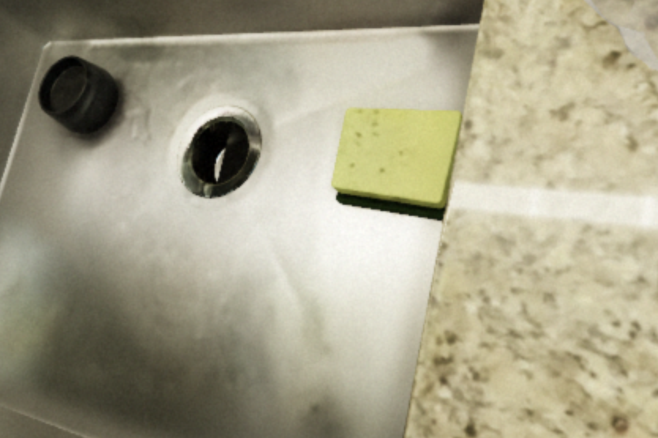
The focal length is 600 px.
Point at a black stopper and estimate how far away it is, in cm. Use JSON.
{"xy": [60, 89], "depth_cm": 60.0}
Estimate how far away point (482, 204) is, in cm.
28.3
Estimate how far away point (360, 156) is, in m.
0.450
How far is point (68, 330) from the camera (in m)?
0.558
